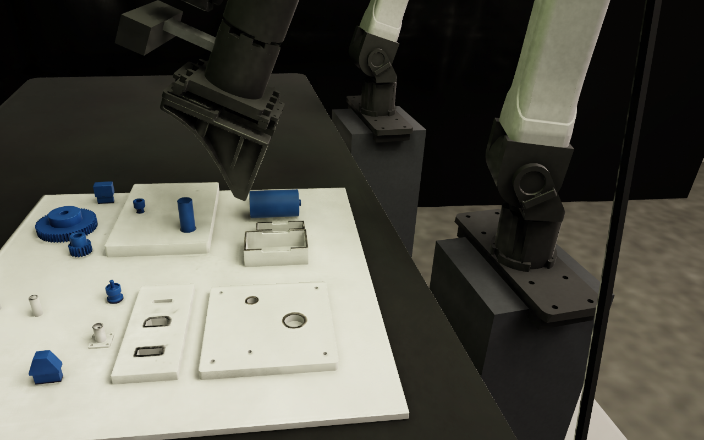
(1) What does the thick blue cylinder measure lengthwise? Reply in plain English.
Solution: Measured end to end, the thick blue cylinder is approximately 6.2 centimeters.
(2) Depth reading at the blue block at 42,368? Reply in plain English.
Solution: The camera is separated from the blue block at 42,368 by 40.5 centimeters.
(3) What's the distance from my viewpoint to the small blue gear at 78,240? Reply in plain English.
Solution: Measured from the camera, the small blue gear at 78,240 is 55.8 centimeters away.
